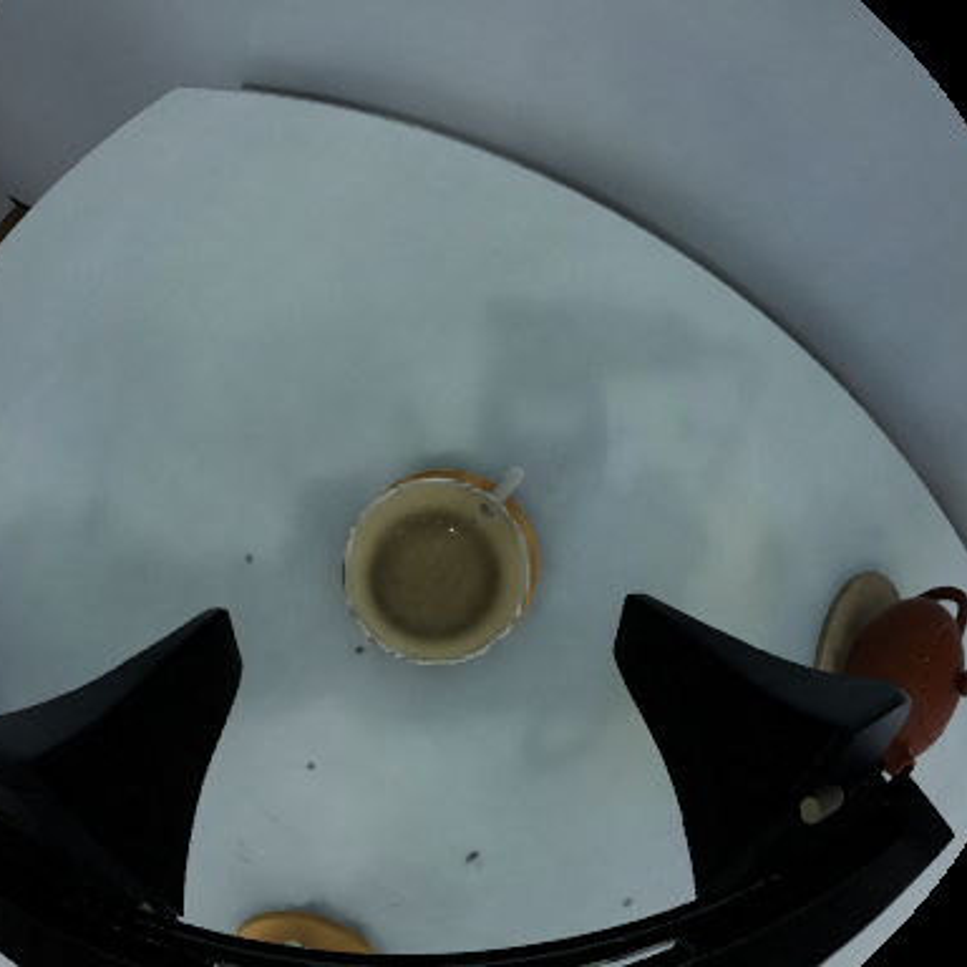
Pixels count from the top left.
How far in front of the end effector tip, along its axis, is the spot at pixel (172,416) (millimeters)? 107 mm forward.
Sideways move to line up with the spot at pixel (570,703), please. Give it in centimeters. Roughly 5.9 cm to the right.
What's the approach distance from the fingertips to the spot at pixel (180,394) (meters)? 0.113 m from the fingertips.
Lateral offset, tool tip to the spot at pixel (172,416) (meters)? It's 0.120 m to the left.
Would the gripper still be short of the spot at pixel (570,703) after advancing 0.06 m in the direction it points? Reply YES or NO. NO
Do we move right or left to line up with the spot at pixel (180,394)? Should be left.
